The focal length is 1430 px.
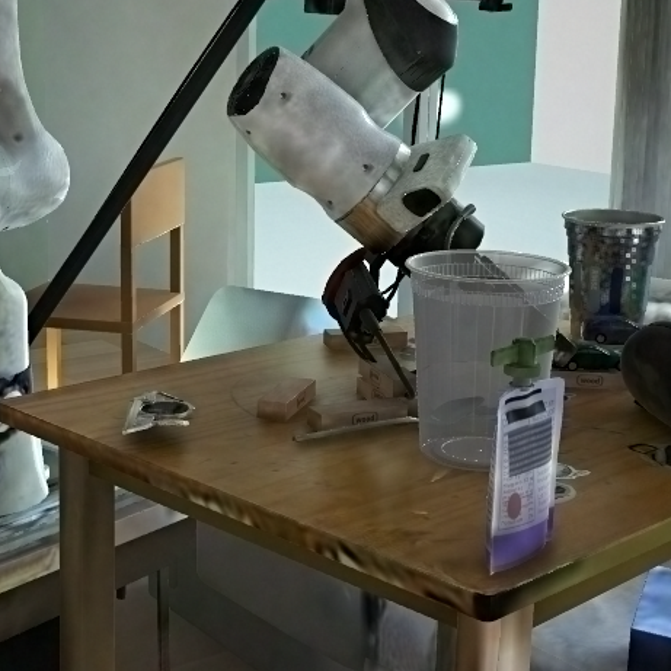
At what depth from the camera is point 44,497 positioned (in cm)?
151.1

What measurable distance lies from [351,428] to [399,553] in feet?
0.74

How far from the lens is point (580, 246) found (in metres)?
1.35

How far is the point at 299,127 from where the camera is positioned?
112.4cm

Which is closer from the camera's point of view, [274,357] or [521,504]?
[521,504]

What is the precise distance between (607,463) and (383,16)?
406 millimetres

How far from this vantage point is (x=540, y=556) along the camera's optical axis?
85.5cm

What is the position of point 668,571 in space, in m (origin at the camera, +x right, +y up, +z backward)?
(0.466, -0.330, -2.014)

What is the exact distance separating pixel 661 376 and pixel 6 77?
2.315ft

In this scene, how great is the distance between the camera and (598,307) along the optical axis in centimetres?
135.3

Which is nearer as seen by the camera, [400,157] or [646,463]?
[646,463]

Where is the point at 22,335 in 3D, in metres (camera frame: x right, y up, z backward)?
(-0.322, 0.000, -1.465)

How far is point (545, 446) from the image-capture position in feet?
2.78

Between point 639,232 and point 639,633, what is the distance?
709 millimetres

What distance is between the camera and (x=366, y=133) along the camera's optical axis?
114.6cm

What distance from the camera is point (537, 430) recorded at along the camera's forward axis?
840 mm

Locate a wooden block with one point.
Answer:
(281, 406)

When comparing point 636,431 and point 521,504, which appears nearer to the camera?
point 521,504
